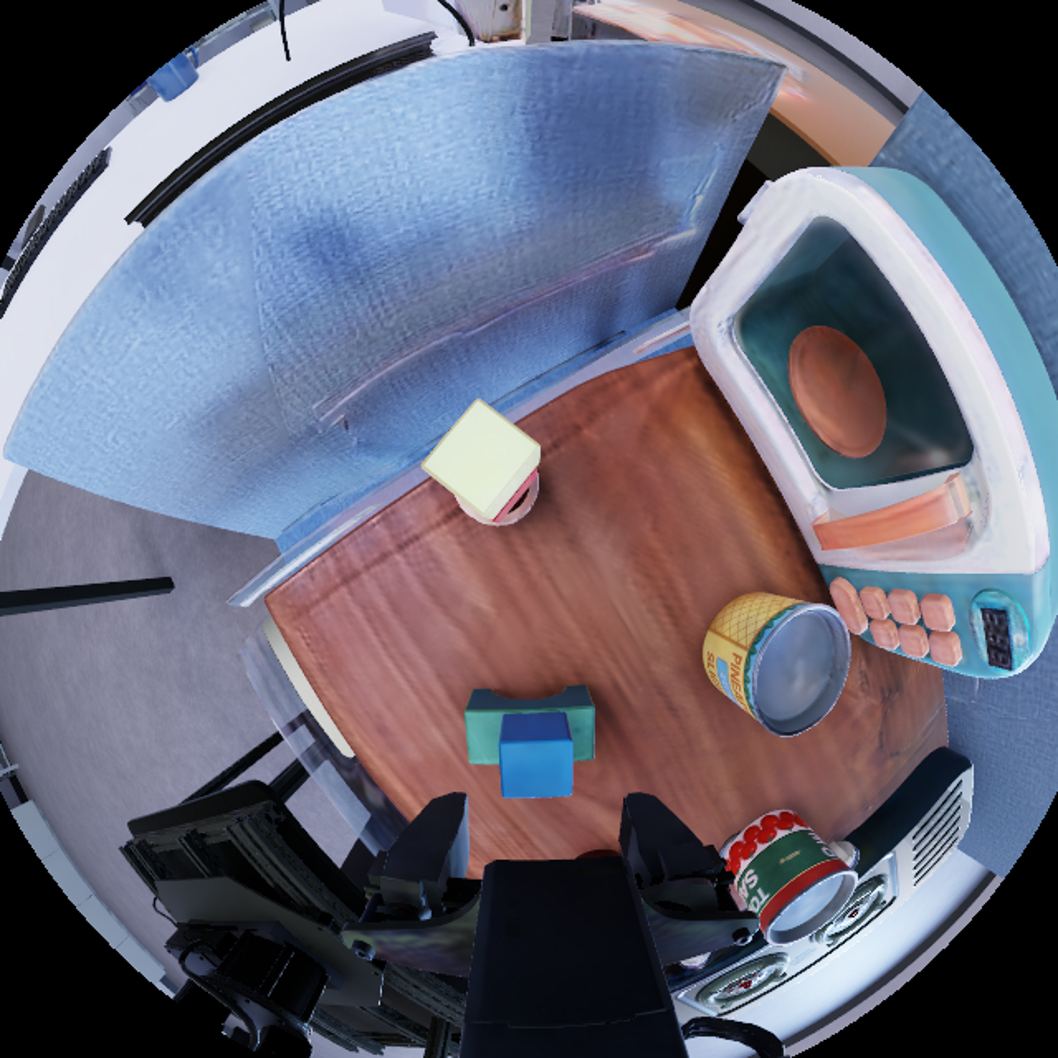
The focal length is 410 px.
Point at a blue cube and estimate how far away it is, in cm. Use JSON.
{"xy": [538, 767], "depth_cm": 14.4}
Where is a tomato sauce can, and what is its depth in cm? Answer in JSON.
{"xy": [802, 891], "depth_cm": 12.3}
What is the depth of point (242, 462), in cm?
30.9
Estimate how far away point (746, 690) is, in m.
0.15
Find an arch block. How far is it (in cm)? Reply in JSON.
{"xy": [481, 703], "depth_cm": 18.3}
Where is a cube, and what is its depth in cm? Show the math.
Location: (493, 457)
Opposite edges: (454, 495), (512, 423)
Span in the image = sqrt((512 - 454)^2 + (495 - 423)^2) = 92 px
Physical span: about 3.1 cm
Depth = focal length * physical span / span in the image = 410 * 3.1 / 92 = 13.8 cm
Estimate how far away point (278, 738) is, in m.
0.61
